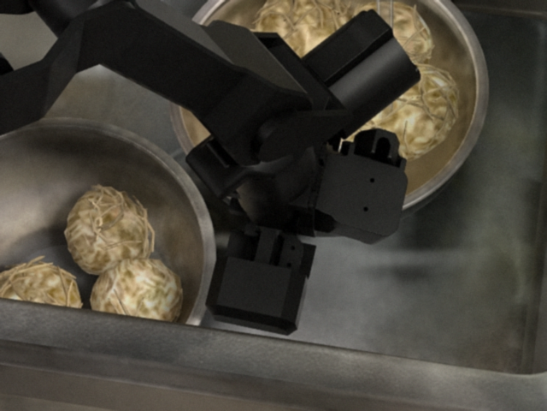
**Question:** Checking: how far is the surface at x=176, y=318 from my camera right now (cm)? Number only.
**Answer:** 117

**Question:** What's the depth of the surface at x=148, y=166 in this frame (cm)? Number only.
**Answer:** 120

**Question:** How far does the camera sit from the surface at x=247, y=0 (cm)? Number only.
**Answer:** 127

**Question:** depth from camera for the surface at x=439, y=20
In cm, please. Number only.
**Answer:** 125

